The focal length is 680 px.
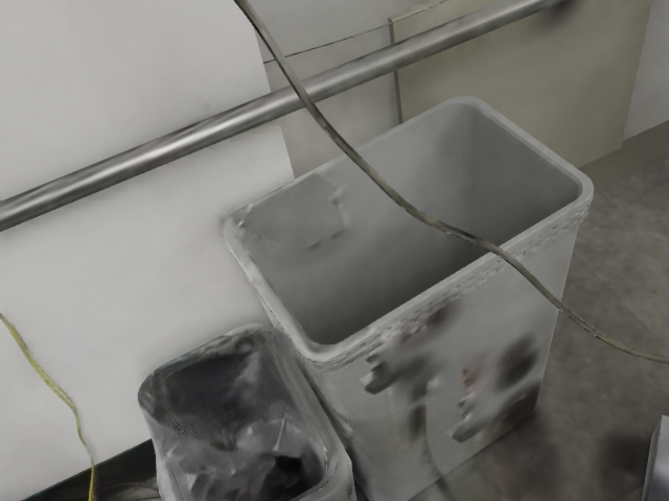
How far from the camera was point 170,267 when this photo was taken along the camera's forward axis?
1.188m

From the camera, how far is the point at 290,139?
1.535 m

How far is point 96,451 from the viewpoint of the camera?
57.10 inches

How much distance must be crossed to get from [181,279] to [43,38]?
0.499m

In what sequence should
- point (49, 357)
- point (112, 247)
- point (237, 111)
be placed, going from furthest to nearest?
point (49, 357) → point (112, 247) → point (237, 111)

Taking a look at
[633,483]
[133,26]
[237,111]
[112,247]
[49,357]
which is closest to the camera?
[133,26]

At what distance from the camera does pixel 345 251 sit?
4.291 feet

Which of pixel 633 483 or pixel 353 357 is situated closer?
pixel 353 357

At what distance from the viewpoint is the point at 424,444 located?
1309 mm

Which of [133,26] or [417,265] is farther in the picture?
[417,265]

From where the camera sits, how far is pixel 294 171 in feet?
5.266

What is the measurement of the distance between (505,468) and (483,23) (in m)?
0.954

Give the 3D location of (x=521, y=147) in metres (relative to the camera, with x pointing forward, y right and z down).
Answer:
(1.133, 0.313, -0.173)

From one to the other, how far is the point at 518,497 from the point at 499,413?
7.37 inches

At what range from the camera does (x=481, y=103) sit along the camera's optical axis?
1196mm

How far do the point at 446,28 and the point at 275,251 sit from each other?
0.474 m

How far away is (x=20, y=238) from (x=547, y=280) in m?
0.842

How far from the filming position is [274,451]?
3.953 ft

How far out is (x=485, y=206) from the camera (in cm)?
133.2

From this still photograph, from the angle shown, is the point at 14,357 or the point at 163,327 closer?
the point at 14,357

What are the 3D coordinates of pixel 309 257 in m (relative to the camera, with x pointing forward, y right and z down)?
(1.265, -0.046, 0.013)

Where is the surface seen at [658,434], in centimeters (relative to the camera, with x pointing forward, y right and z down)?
(138.1, 66.2, 37.8)

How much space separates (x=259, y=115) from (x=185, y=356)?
46.1 cm
